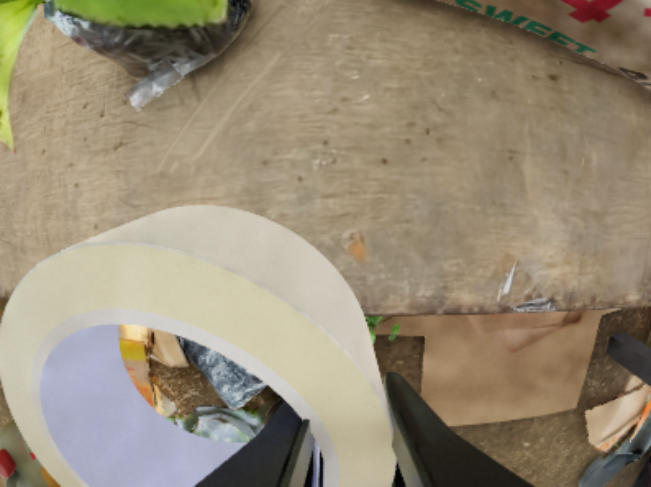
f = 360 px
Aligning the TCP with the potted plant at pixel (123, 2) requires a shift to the left.
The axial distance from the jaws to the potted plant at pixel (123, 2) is 0.039 metres.
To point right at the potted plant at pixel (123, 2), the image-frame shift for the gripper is up.
